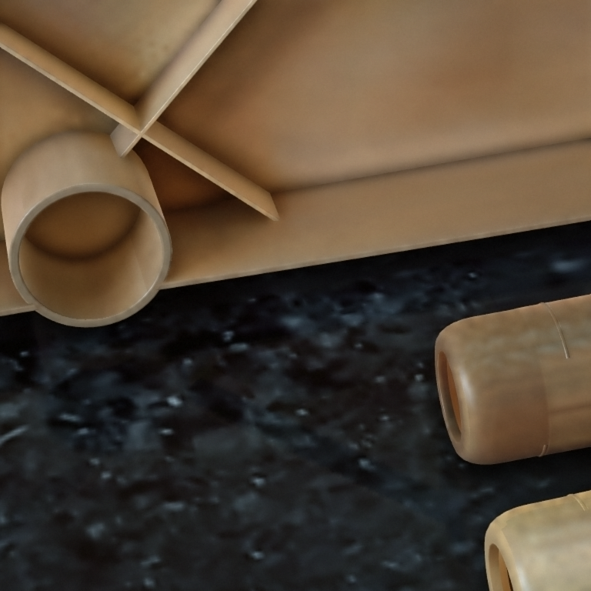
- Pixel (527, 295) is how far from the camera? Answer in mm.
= 557
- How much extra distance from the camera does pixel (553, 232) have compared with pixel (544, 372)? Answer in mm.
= 101
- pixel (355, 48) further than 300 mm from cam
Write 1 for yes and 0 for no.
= 1
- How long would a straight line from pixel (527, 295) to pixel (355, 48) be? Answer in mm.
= 85
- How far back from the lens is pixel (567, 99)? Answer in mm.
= 590
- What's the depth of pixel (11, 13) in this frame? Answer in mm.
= 542
